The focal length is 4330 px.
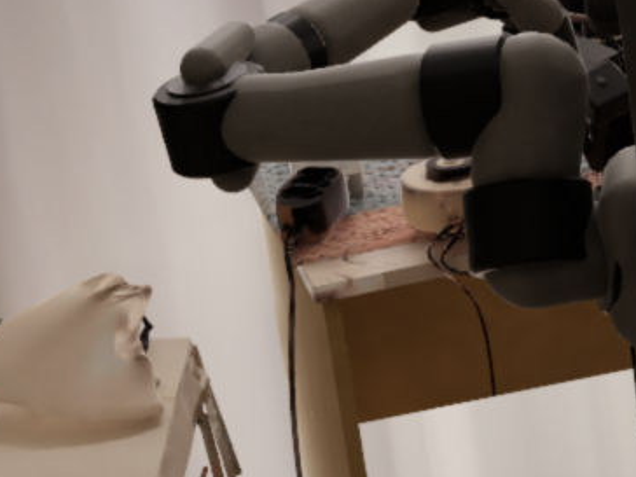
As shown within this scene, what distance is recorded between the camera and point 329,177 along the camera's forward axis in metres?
3.67

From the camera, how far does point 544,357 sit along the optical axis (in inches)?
161.71

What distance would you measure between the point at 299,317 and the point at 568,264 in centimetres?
74.1

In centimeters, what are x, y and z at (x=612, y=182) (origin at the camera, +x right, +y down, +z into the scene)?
(21.3, -4.0, 312.8)

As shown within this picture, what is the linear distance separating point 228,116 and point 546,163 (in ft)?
0.86

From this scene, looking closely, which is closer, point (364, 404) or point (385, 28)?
point (385, 28)

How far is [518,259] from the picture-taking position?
122.49 inches

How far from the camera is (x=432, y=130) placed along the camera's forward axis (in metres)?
3.15

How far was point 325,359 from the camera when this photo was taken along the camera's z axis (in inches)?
144.31

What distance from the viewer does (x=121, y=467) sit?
3457 mm

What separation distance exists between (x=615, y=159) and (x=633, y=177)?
51 mm

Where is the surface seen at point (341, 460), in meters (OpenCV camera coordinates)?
(0.020, 0.190, 3.705)

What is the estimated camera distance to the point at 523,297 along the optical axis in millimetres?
3135

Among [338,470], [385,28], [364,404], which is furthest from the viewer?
[364,404]

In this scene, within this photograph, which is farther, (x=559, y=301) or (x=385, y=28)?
(x=385, y=28)

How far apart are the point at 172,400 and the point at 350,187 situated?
0.908 ft

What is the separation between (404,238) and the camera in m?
3.62
